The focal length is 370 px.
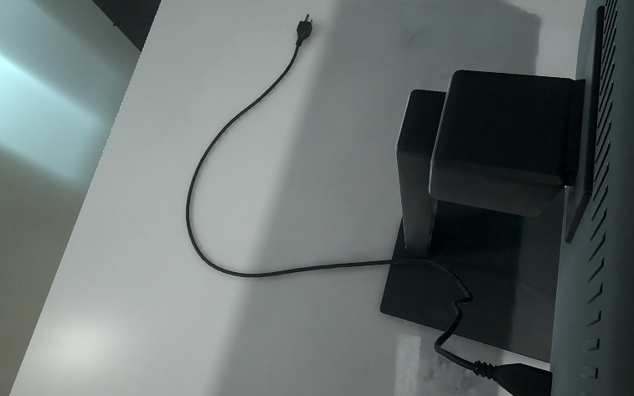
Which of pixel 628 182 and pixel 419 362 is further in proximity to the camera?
pixel 419 362

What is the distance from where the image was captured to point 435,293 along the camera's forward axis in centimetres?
49.5

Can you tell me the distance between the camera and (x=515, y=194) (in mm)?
225

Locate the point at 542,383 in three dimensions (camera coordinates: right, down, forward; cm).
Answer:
(15.6, 12.9, 25.8)

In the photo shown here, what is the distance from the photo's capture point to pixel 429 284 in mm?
501

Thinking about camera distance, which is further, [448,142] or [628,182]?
[448,142]

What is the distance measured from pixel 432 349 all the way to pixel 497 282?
4.74 inches

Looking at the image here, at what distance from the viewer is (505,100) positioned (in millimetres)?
226

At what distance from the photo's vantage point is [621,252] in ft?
0.357

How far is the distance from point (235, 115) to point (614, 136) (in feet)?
2.063

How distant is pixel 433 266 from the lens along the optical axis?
50.8cm

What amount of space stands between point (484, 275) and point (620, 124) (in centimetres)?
40.1

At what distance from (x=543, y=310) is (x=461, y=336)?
0.340ft

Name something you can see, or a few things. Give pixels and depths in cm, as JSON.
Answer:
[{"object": "monitor cable", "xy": [304, 30], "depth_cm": 70.7}]

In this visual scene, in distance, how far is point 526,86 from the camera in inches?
8.90

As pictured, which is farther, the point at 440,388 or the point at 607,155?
the point at 440,388

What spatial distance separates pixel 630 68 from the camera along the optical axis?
4.96 inches

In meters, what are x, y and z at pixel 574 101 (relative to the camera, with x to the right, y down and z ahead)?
(0.149, -0.056, 0.216)
